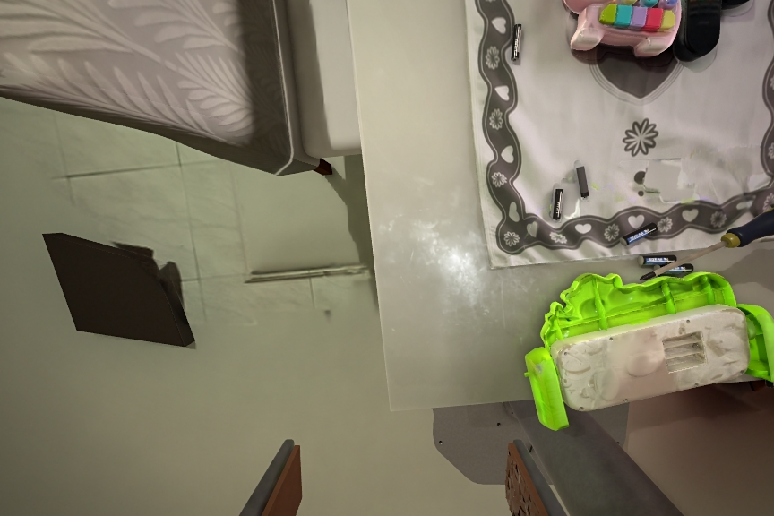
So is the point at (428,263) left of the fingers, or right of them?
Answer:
right
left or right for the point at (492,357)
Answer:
I'm going with right.
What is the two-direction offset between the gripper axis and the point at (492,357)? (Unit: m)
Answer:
Go 0.137 meters right and 0.116 meters down.
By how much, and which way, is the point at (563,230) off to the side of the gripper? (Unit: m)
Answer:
Maybe 0.235 meters right.
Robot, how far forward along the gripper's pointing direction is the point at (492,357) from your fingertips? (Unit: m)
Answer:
0.363 meters forward.
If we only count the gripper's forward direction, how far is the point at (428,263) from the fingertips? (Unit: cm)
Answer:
Looks like 36.2 centimeters.
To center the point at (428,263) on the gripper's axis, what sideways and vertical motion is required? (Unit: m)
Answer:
It's 0.036 meters right and 0.032 meters up in the gripper's frame.
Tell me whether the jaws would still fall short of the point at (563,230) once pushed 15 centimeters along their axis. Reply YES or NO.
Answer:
YES
